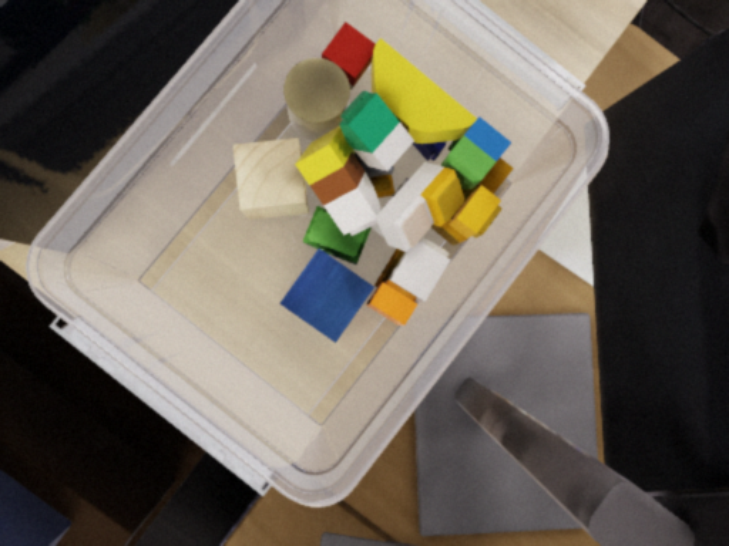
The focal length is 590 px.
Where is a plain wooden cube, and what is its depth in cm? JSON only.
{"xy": [259, 169], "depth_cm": 45.3}
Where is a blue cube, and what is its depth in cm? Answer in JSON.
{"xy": [336, 286], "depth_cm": 45.1}
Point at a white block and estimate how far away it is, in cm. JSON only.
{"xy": [412, 269], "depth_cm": 45.9}
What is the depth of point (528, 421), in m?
0.439
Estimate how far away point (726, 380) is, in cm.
31.0
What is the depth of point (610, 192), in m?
0.436
